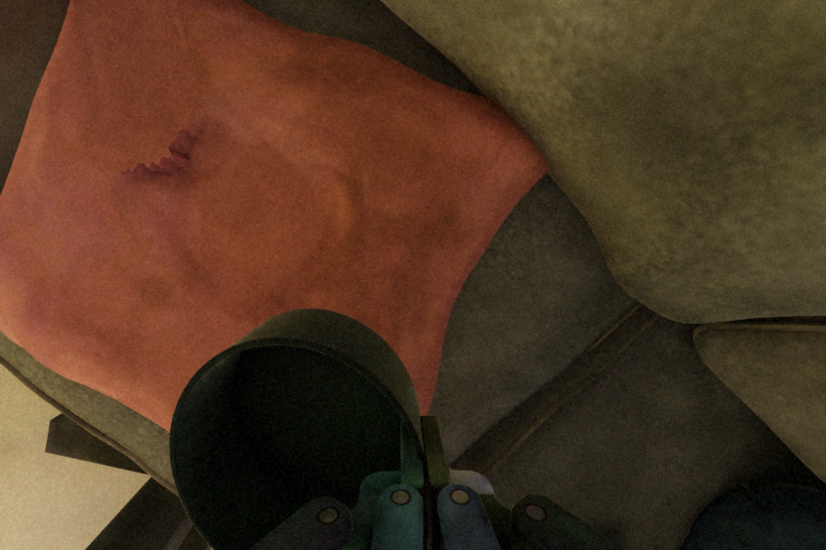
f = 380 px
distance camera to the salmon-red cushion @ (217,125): 0.282 metres
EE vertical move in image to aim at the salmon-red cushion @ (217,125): Up
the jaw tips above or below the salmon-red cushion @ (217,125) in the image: Below
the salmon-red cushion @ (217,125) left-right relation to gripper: Left
